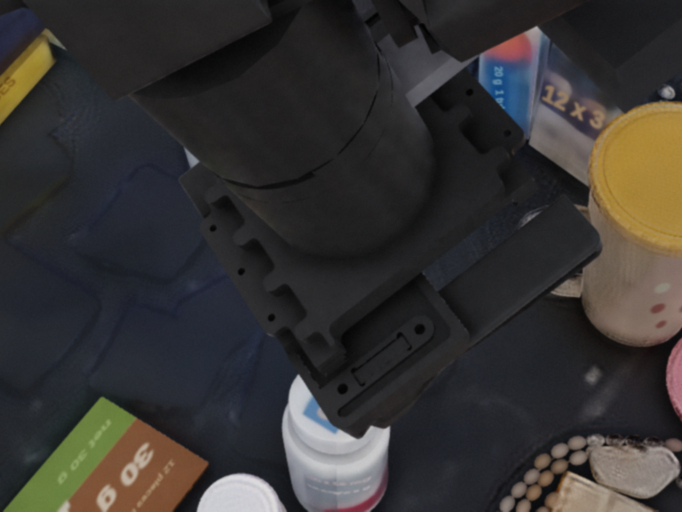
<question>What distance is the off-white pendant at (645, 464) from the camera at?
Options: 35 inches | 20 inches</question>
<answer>20 inches</answer>
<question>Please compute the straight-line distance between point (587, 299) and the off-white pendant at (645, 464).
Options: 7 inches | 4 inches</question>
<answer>4 inches</answer>
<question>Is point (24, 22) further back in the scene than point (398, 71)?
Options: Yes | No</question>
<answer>Yes</answer>
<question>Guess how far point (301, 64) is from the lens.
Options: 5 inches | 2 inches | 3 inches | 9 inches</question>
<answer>9 inches</answer>
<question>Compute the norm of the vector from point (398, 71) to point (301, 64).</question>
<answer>3 inches</answer>
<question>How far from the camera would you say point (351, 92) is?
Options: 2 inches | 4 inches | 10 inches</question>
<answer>10 inches</answer>
